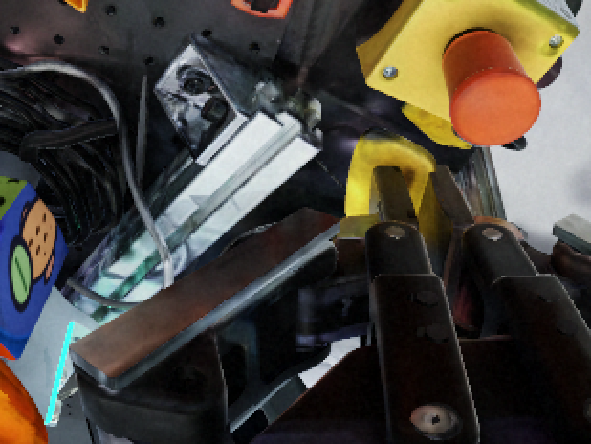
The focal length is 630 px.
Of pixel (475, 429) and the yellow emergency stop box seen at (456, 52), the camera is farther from the yellow emergency stop box seen at (456, 52).
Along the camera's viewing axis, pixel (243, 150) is 31.1 centimetres out.
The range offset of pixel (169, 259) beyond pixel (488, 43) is 10.4 centimetres.
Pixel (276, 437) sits 8.1 centimetres from the camera.
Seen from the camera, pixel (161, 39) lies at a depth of 30.6 centimetres.
